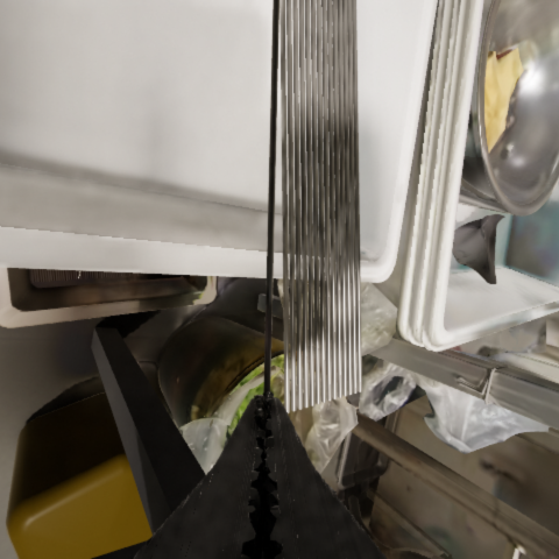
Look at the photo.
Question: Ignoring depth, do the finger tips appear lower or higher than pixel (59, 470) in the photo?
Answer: higher

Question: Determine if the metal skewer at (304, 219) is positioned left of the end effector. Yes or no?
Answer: no

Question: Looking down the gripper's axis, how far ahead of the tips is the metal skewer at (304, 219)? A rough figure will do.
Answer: 7 cm

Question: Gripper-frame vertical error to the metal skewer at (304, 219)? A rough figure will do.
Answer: up by 4 cm

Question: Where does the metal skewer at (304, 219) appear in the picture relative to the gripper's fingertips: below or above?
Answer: above

